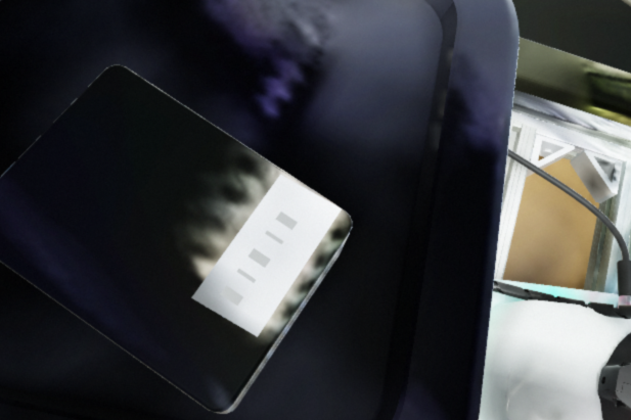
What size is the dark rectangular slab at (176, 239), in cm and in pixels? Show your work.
Actual size ≈ 15.6 cm
Endpoints: (36, 139), (293, 322)
Size in pixels = √((293 - 36)² + (322 - 139)²) = 315 px
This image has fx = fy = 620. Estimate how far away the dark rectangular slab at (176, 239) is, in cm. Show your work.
Distance from the camera = focal length · actual size / size in pixels = 620 · 15.6 / 315 = 30.7 cm
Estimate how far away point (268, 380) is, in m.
0.33
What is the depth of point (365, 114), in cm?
39.2
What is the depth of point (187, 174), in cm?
30.8
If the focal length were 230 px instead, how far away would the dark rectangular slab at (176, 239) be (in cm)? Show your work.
Distance from the camera = focal length · actual size / size in pixels = 230 · 15.6 / 315 = 11.4 cm
